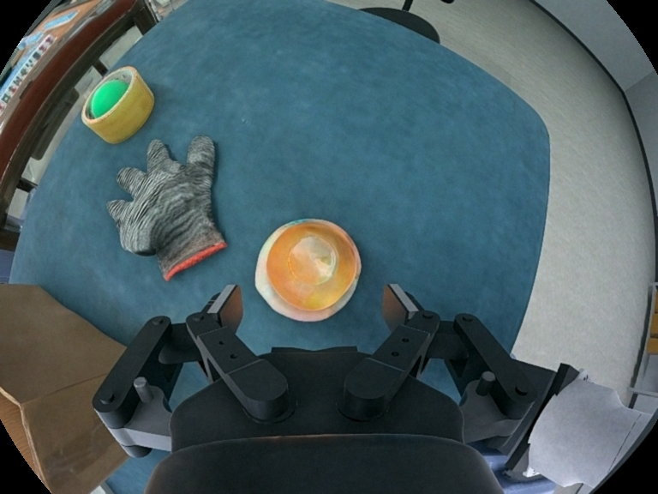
fingertip-to-grey glove located at x=180, y=208 lateral offset	left by 11.8 cm
fingertip-to-yellow tape roll located at x=126, y=119 lateral offset	left by 22.0 cm
fingertip-to-spot at pixel x=195, y=141 lateral offset	left by 11.6 cm
fingertip-to-spot at pixel x=51, y=302 lateral offset	left by 33.3 cm
fingertip-to-spot at pixel x=124, y=123 lateral offset	left by 22.4 cm
